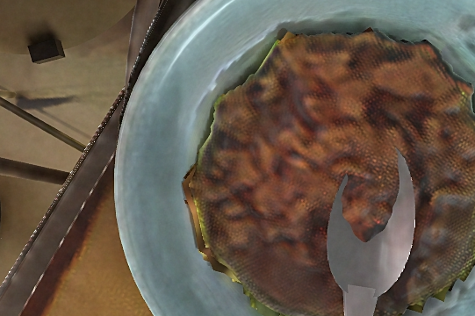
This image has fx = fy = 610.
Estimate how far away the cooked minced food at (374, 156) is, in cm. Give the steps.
Physical size ≈ 12.4 cm
Edges: (242, 285), (459, 75)
Size in the image = √((459 − 242)² + (285 − 75)²) = 302 px
Depth = focal length × physical size / size in the image = 610 × 12.4 / 302 = 25.0 cm
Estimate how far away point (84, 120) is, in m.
1.10
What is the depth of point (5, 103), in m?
0.88
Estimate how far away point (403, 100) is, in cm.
23.9
